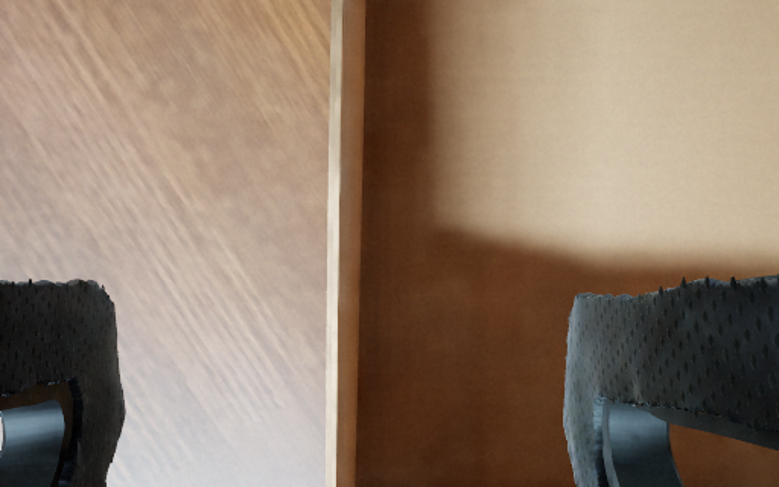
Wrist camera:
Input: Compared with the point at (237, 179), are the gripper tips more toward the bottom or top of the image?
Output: The gripper tips are closer to the bottom edge than the point at (237, 179).
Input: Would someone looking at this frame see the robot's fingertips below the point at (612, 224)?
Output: Yes.
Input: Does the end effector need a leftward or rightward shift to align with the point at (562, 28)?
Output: It's right for the point at (562, 28).
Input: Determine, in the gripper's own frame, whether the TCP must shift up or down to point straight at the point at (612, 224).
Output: Move the gripper down.
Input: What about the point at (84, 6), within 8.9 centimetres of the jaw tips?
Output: No.
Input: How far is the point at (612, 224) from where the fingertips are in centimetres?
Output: About 14.5 centimetres.
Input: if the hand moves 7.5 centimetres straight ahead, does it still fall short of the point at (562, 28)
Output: Yes.
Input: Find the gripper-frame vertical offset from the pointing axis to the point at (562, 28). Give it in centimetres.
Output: Estimate: 3.1 centimetres up.
